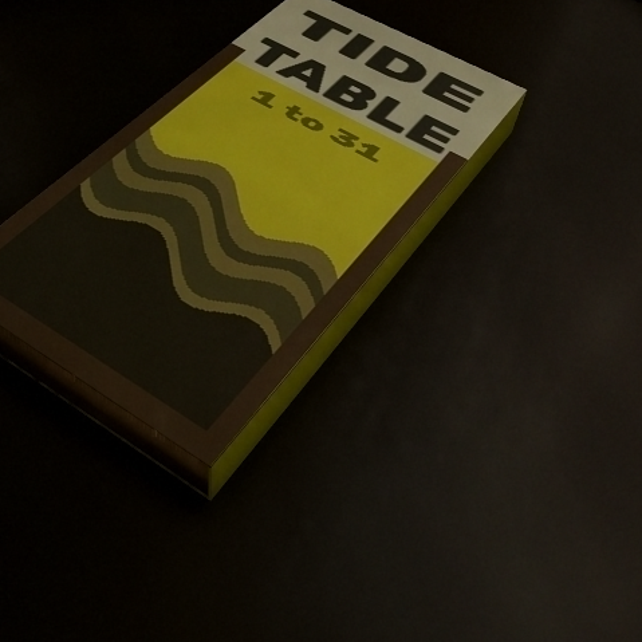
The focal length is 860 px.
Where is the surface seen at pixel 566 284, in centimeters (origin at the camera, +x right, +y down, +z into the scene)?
(7.6, -1.1, 27.0)

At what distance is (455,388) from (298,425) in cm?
4.6

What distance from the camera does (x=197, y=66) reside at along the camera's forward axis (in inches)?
12.42

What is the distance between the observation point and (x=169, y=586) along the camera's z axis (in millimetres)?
200

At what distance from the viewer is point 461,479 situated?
22.6 centimetres

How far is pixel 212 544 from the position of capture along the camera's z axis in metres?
0.207

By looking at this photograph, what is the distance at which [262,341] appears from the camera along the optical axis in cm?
22.3

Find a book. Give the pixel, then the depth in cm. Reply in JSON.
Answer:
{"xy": [213, 268], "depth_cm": 23.5}

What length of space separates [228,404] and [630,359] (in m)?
0.122

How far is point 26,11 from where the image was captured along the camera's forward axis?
32.5 centimetres

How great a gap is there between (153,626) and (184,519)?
0.088ft

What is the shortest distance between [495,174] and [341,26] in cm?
7.6

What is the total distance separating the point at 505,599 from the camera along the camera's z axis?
0.207 m

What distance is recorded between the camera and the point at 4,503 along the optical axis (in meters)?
0.208

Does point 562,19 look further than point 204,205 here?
Yes

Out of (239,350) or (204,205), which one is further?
(204,205)

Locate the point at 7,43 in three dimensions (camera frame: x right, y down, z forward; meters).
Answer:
(-0.115, -0.101, 0.313)
